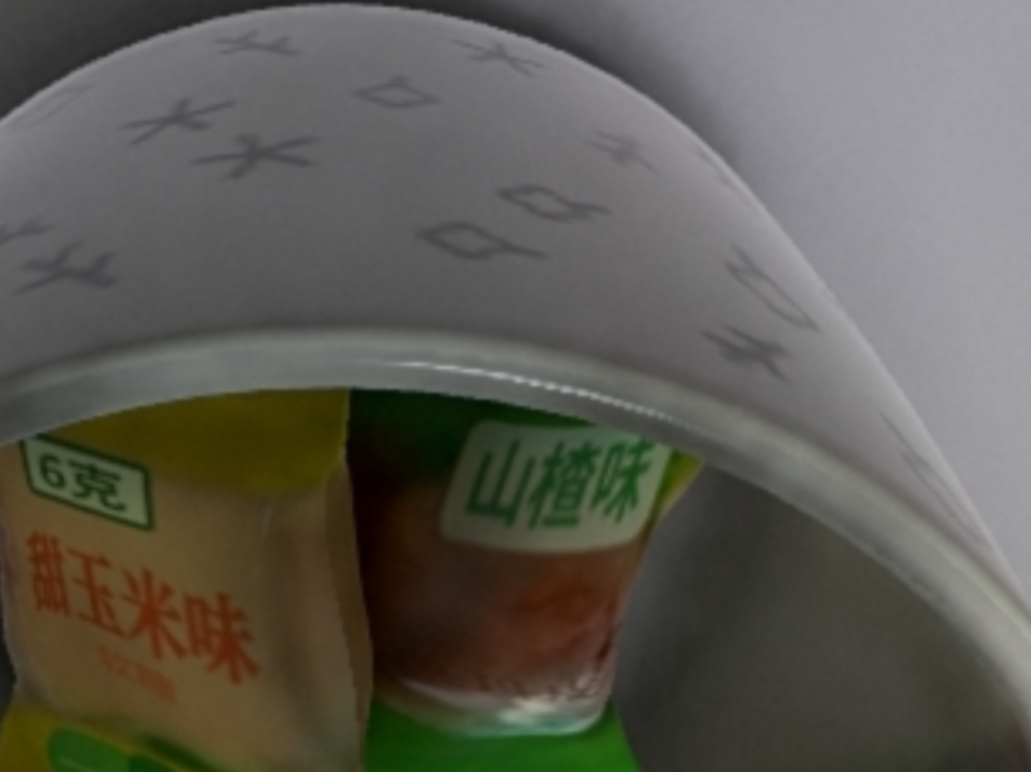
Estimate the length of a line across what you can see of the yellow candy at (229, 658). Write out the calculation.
Real size ≈ 2.5 cm
Endpoints: (13, 664), (372, 655)
Apparent size = √((372 - 13)² + (664 - 655)²) = 359 px
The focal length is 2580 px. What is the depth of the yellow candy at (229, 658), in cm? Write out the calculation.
Distance = focal length × real size / apparent size = 2580 × 2.5 / 359 = 18.0 cm
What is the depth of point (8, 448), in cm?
16.7
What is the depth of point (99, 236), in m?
0.131
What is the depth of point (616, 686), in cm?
19.3
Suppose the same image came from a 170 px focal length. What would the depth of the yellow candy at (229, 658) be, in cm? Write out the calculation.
Distance = focal length × real size / apparent size = 170 × 2.5 / 359 = 1.2 cm
